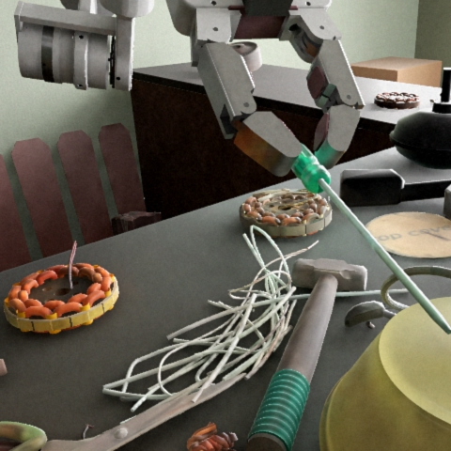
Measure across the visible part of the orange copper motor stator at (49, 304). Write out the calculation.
Actual span ≈ 10.4 cm
Opposite edges: (19, 327), (102, 267)
Apparent span = √((102 − 19)² + (327 − 267)²) = 102 px
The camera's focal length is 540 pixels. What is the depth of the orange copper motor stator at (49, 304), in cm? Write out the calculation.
Depth = focal length × actual span / apparent span = 540 × 10.4 / 102 = 55.1 cm
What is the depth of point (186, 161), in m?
2.141
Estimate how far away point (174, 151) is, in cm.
218.7
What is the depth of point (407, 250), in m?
0.699
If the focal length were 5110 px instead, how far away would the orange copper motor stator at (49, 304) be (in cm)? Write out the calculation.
Depth = focal length × actual span / apparent span = 5110 × 10.4 / 102 = 521.0 cm
